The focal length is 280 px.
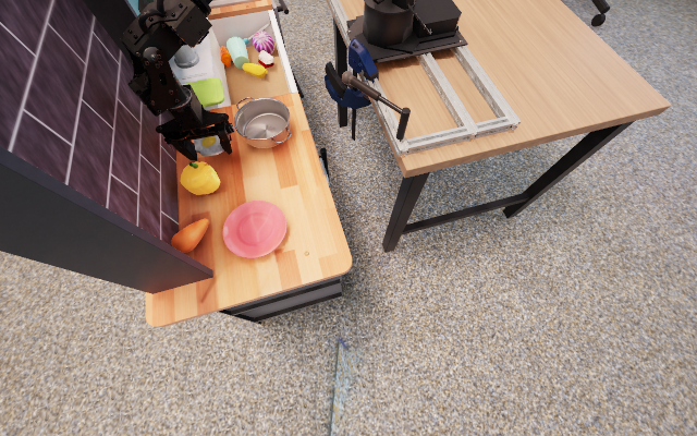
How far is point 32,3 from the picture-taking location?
267mm

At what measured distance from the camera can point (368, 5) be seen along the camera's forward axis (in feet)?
1.72

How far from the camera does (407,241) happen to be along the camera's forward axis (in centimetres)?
98.8

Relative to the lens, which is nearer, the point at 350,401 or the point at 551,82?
the point at 551,82

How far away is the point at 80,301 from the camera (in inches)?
35.55

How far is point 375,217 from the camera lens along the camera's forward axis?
1.03 m

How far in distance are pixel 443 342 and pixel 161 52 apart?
0.92m

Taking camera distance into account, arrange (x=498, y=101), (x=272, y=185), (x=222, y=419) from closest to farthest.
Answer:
1. (x=272, y=185)
2. (x=498, y=101)
3. (x=222, y=419)

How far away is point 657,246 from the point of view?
3.203ft

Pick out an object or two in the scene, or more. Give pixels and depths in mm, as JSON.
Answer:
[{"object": "silver metal pot", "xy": [261, 128], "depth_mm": 519}, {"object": "pink plate", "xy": [249, 230], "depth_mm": 428}, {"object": "yellow toy pumpkin", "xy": [194, 180], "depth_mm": 425}, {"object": "mint green cup", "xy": [235, 44], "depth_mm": 698}, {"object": "orange toy vegetable", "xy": [196, 231], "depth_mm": 411}]

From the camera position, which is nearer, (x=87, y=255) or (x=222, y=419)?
(x=87, y=255)

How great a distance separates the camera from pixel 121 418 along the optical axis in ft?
2.52

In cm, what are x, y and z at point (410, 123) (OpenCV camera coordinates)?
(11.6, -17.8, 52.6)

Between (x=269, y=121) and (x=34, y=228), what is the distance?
1.246 feet

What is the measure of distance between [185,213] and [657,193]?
1.58 metres

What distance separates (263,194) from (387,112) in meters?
0.27

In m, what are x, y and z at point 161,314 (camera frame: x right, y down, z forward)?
(-0.255, 0.132, 0.380)

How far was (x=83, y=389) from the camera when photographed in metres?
0.80
